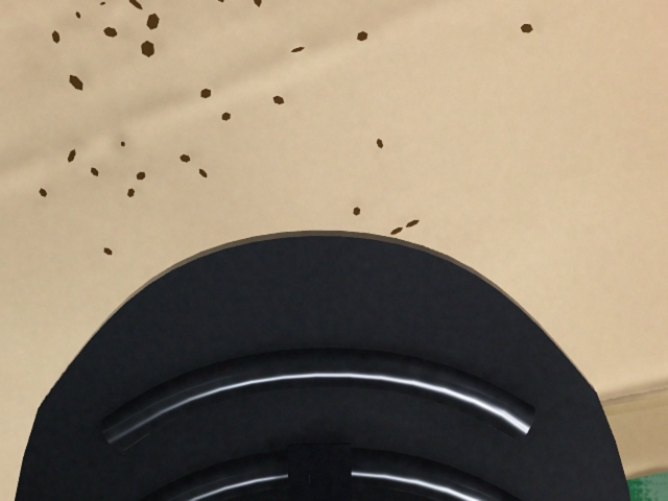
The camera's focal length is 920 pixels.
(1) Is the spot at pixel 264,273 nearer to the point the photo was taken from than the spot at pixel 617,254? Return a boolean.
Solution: True
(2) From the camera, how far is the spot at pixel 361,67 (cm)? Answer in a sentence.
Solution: Judging by eye, the spot at pixel 361,67 is 18.0 centimetres from the camera.
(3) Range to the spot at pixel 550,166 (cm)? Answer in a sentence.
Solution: The spot at pixel 550,166 sits 19.4 centimetres from the camera.
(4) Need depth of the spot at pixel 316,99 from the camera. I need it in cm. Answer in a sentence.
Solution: The estimated depth of the spot at pixel 316,99 from the camera is 18.4 centimetres.
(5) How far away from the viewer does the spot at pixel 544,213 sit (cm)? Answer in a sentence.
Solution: The depth of the spot at pixel 544,213 is 20.1 centimetres.
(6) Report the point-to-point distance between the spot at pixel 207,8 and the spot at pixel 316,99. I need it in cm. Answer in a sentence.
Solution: The 3D distance between the spot at pixel 207,8 and the spot at pixel 316,99 comes to 2.8 centimetres.
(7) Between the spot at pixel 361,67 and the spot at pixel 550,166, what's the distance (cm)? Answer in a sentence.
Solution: The straight-line distance between the spot at pixel 361,67 and the spot at pixel 550,166 is 4.6 centimetres.
